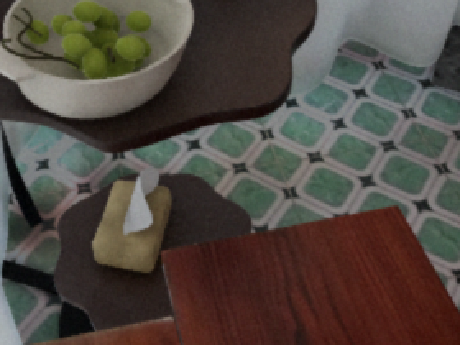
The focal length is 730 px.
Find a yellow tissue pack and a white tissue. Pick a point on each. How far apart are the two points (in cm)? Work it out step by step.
Yellow tissue pack: pixel (140, 255), depth ≈ 102.0 cm
White tissue: pixel (151, 176), depth ≈ 106.5 cm
Difference across the image ≈ 10.5 cm
Depth difference = 106.5 − 102.0 = 4.5 cm
Total distance = √(difference across the image² + depth difference²) = √(10.5² + 4.5²) = 11.4 cm
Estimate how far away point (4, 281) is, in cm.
127.2
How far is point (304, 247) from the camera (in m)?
0.704
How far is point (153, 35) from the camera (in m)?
0.729
